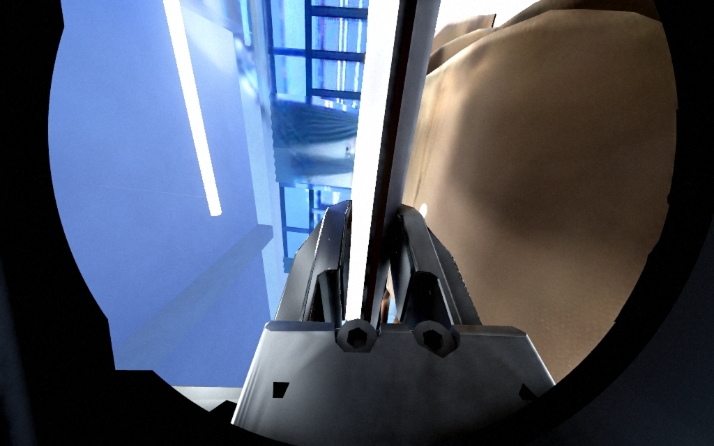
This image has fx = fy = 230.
The point at 420,124 appears at a camera distance of 34.3 cm.
From where the picture was taken, the point at 494,199 is about 21.6 cm away.
Of the pair the point at 570,339 and the point at 612,210, the one farther out is the point at 570,339.
The point at 494,199 lies at a distance from the point at 611,308 of about 10.9 cm.
From where the picture was taken, the point at 611,308 is about 14.6 cm away.
The camera sees the point at 627,134 at a depth of 13.3 cm.
